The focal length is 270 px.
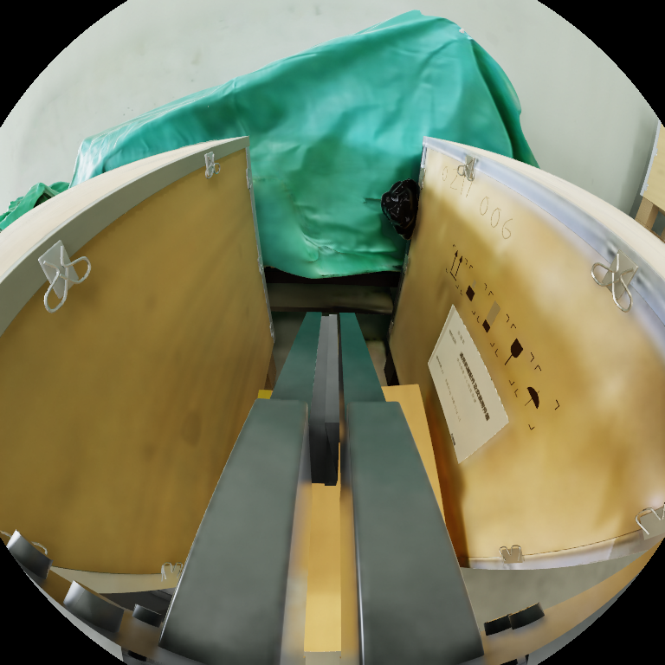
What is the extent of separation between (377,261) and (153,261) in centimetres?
54.5

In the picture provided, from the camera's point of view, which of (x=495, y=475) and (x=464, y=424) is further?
(x=464, y=424)

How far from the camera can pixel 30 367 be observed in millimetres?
86

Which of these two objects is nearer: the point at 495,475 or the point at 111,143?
the point at 495,475

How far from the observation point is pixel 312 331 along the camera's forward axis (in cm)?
6.2

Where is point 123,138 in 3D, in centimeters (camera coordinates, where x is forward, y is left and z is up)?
(41.8, 54.8, 50.9)

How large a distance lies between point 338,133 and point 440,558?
2.148 feet

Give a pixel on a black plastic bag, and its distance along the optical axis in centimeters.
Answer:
(406,208), 49.0 centimeters

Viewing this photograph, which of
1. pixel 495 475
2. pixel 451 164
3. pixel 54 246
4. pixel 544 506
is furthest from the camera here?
pixel 451 164

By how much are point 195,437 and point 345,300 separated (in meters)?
0.581

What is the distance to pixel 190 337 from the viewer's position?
311 mm

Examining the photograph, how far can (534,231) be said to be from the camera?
208 millimetres

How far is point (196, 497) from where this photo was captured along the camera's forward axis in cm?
28.8

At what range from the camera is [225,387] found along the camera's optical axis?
16.90 inches

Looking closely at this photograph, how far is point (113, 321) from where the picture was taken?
171 mm

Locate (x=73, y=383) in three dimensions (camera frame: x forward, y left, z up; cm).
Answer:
(12.4, 18.2, -3.5)

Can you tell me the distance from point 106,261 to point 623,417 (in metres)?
0.419

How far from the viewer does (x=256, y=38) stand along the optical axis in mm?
528
